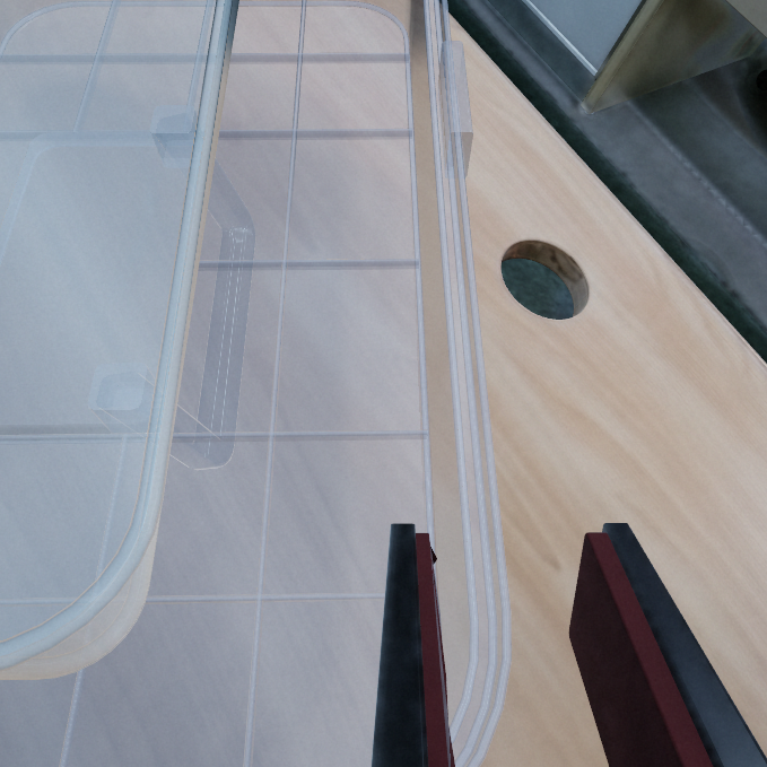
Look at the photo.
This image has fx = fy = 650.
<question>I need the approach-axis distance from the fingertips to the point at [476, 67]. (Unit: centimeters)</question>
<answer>Approx. 37.4 cm.</answer>
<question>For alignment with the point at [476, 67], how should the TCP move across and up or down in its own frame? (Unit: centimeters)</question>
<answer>To line the gripper up with the point at [476, 67] in its own frame, it should move 3.7 cm to the right and 6.5 cm up.</answer>
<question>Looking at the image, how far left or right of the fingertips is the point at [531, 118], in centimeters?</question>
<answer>Around 6.9 cm to the right.</answer>
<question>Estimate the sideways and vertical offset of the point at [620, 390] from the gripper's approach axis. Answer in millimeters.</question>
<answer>Go 95 mm to the right and 74 mm down.</answer>
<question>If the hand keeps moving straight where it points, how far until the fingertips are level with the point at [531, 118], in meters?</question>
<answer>0.350 m from the fingertips.</answer>
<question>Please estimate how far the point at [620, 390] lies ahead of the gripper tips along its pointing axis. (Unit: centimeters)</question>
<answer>20.4 cm in the pointing direction.</answer>
